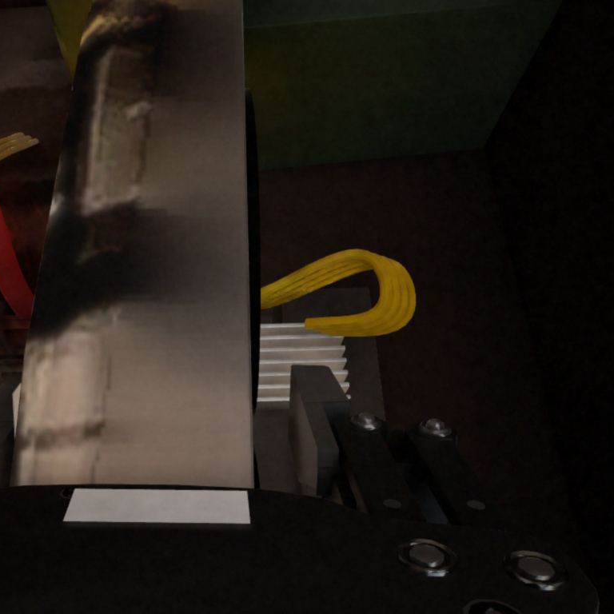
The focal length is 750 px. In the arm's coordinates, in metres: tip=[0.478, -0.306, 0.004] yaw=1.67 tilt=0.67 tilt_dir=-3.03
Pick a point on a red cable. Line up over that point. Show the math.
Red cable: at (4, 260)
Where the gripper would land: (181, 487)
Offset right in the picture ≈ -0.047 m
Offset up in the picture ≈ 0.053 m
Picture right, in the arm's axes = (cos(yaw), sin(yaw)) = (cos(1.67), sin(1.67)) = (-0.099, 0.995)
Picture up, in the arm's axes = (-sin(yaw), cos(yaw)) = (-0.995, -0.099)
Move = offset right × picture right + offset up × picture up = -0.047 × (-0.099, 0.995) + 0.053 × (-0.995, -0.099) = (-0.048, -0.052) m
New position = tip + move = (0.478, -0.306) + (-0.048, -0.052) = (0.430, -0.358) m
Distance to move = √((-0.048)² + (-0.052)²) = 0.071 m
Lined up before the move (within 0.02 m)? 0.071 ≥ 0.02, so no
